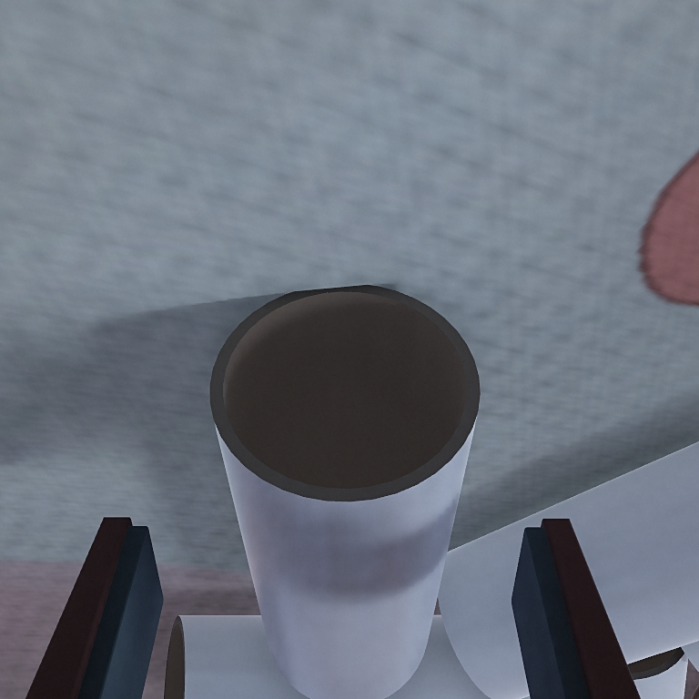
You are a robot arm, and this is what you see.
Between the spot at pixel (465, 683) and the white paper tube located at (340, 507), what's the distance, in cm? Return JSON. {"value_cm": 12.6}
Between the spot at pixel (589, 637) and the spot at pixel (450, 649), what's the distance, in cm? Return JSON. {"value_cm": 11.4}
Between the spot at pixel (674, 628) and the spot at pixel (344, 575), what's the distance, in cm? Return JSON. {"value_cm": 9.1}
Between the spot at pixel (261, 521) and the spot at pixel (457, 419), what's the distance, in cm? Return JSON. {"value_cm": 3.5}
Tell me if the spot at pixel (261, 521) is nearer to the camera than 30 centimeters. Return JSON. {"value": true}
